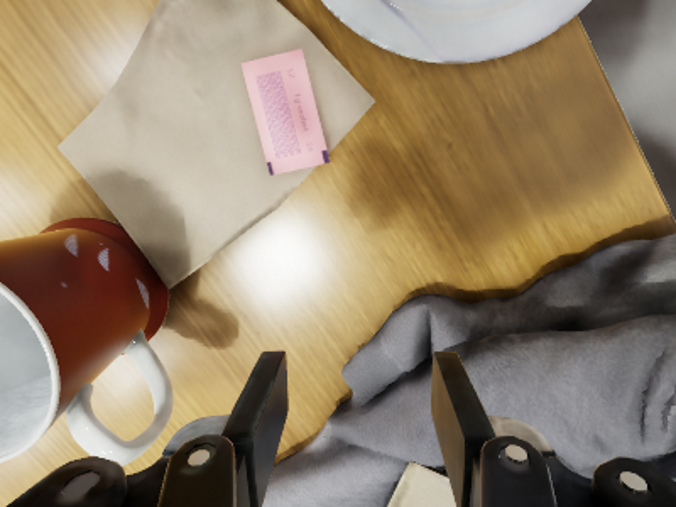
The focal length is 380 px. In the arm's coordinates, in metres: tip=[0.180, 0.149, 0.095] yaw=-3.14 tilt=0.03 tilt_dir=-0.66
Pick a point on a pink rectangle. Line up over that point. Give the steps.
Pink rectangle: pixel (276, 75)
Where the gripper would land: (365, 266)
Error right in the image ≈ -0.048 m
Error up in the image ≈ 0.108 m
Image right, in the arm's axes = (cos(yaw), sin(yaw)) = (cos(-3.14), sin(-3.14)) = (-1.000, -0.002)
Image up, in the arm's axes = (-sin(yaw), cos(yaw)) = (0.002, -1.000)
Move = error right * image right + error up * image up = -0.048 * (-1.000, -0.002) + 0.108 * (0.002, -1.000) = (0.048, -0.108) m
Target = tip + move = (0.180, 0.149) + (0.048, -0.108) = (0.228, 0.041) m
Length of the move = sqrt(0.048^2 + (-0.108)^2) = 0.118 m
Lined up to begin with (within 0.02 m)? 0.118 >= 0.02, so no
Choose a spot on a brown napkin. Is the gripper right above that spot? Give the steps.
Brown napkin: pixel (193, 103)
Where the gripper would land: (365, 266)
Error right in the image ≈ -0.094 m
Error up in the image ≈ 0.094 m
Image right, in the arm's axes = (cos(yaw), sin(yaw)) = (cos(-3.14), sin(-3.14)) = (-1.000, -0.002)
Image up, in the arm's axes = (-sin(yaw), cos(yaw)) = (0.002, -1.000)
Move = error right * image right + error up * image up = -0.094 * (-1.000, -0.002) + 0.094 * (0.002, -1.000) = (0.094, -0.094) m
Target = tip + move = (0.180, 0.149) + (0.094, -0.094) = (0.274, 0.055) m
Length of the move = sqrt(0.094^2 + (-0.094)^2) = 0.133 m
Lined up (within 0.02 m)? 0.133 >= 0.02, so no
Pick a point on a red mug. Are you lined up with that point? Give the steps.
Red mug: pixel (98, 301)
Where the gripper would land: (365, 266)
Error right in the image ≈ -0.125 m
Error up in the image ≈ -0.002 m
Image right, in the arm's axes = (cos(yaw), sin(yaw)) = (cos(-3.14), sin(-3.14)) = (-1.000, -0.002)
Image up, in the arm's axes = (-sin(yaw), cos(yaw)) = (0.002, -1.000)
Move = error right * image right + error up * image up = -0.125 * (-1.000, -0.002) + (-0.002) * (0.002, -1.000) = (0.125, 0.002) m
Target = tip + move = (0.180, 0.149) + (0.125, 0.002) = (0.305, 0.151) m
Length of the move = sqrt(0.125^2 + 0.002^2) = 0.125 m
Lined up (within 0.02 m)? 0.125 >= 0.02, so no
